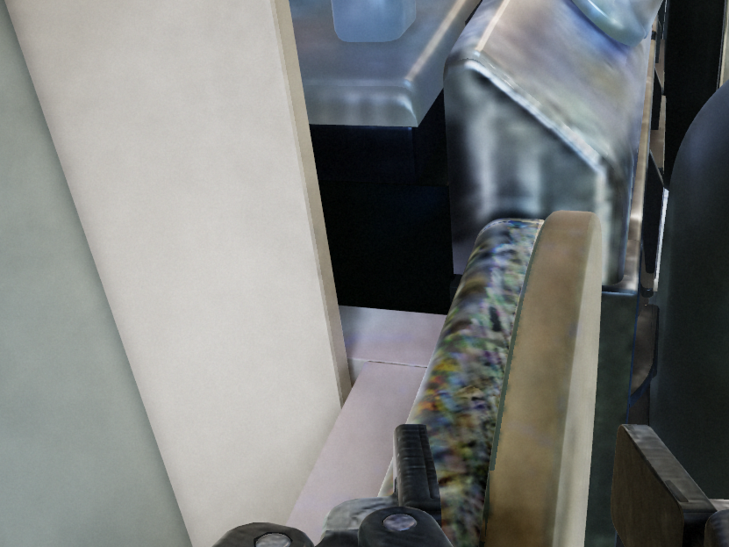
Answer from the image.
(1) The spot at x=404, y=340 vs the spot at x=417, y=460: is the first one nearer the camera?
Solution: no
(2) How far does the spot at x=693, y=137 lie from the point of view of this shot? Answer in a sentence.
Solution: Measured from the camera, the spot at x=693, y=137 is 35.5 cm away.
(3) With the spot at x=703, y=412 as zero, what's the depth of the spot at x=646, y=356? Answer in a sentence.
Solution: The depth offset of the spot at x=646, y=356 relative to the spot at x=703, y=412 is 5.3 cm.
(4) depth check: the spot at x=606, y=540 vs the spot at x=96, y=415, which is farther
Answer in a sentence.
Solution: Of the spot at x=606, y=540 and the spot at x=96, y=415, the camera is farther from the spot at x=606, y=540.
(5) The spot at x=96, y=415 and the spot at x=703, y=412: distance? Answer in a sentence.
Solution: In the real scene, the spot at x=96, y=415 and the spot at x=703, y=412 are separated by 22.2 cm, point to point.
